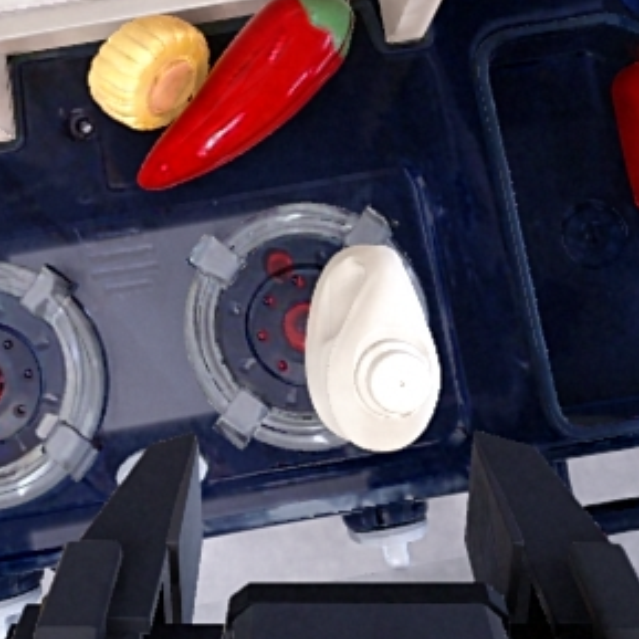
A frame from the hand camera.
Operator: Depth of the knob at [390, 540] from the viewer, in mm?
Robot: About 299 mm.
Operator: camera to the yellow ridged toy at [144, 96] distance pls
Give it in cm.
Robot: About 26.2 cm.
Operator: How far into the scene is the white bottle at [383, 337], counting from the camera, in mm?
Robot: About 201 mm.
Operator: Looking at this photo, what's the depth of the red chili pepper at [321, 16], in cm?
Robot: About 26.1 cm.
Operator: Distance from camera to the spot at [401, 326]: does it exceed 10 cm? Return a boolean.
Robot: True
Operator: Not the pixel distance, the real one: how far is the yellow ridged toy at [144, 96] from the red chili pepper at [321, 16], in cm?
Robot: About 6.1 cm.
